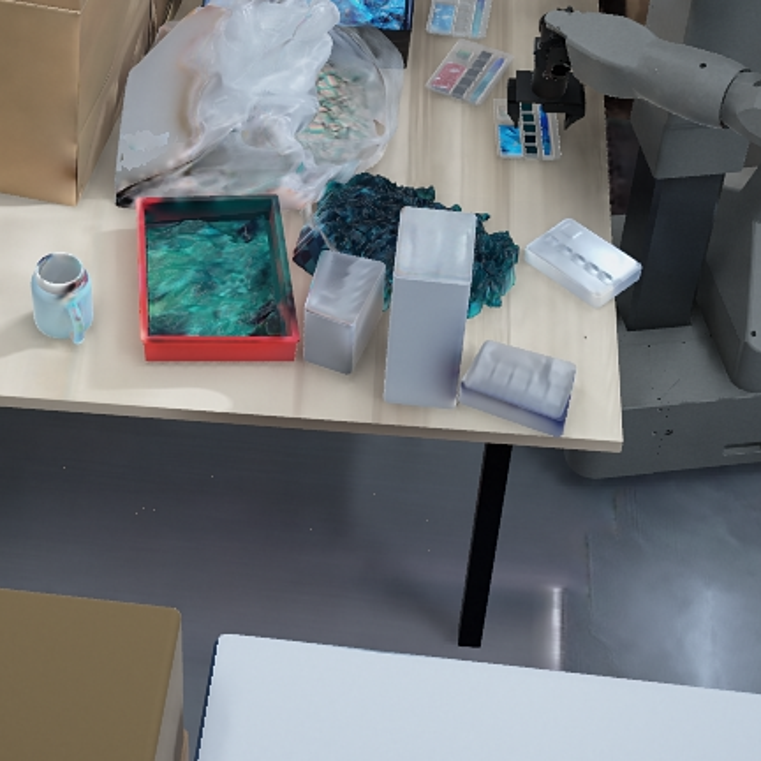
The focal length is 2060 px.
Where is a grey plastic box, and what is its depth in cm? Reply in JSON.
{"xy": [354, 300], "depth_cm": 303.2}
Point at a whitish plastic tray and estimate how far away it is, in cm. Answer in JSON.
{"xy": [550, 254], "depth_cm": 321.1}
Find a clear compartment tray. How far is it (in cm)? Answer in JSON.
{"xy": [554, 148], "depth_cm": 340.5}
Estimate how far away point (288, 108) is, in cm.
326.8
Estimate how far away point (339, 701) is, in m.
2.045
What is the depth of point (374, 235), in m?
3.216
